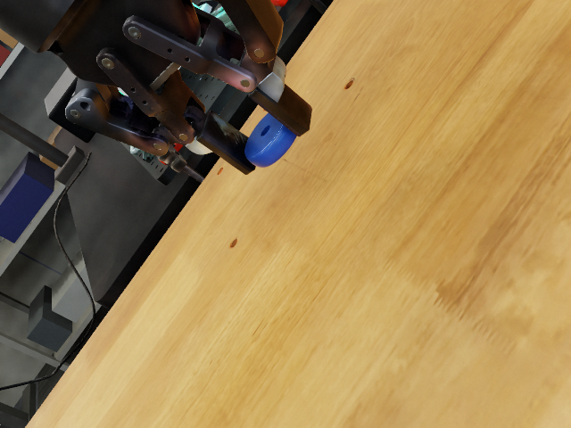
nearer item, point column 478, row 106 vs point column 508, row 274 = point column 508, row 274
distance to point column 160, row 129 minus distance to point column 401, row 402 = 6.7 cm
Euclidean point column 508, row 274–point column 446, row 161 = 9.5 cm
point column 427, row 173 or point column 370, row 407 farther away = point column 427, row 173
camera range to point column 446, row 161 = 34.7 cm
